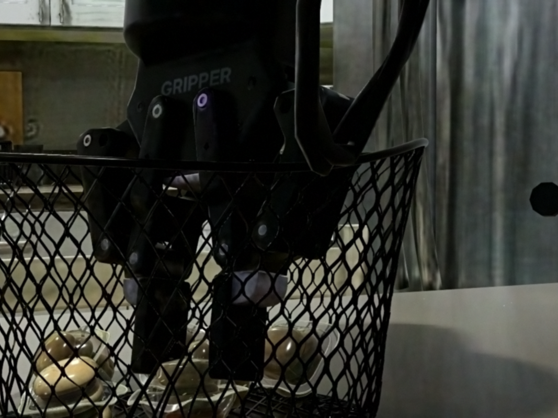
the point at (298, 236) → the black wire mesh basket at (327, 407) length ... 11.0 cm
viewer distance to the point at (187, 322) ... 33.8 cm
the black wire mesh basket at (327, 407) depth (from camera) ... 42.3 cm
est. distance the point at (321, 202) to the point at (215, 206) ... 4.0 cm
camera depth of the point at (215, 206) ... 37.1 cm
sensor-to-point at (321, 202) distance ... 35.8 cm
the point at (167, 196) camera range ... 39.9 cm
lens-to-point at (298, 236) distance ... 34.1 cm
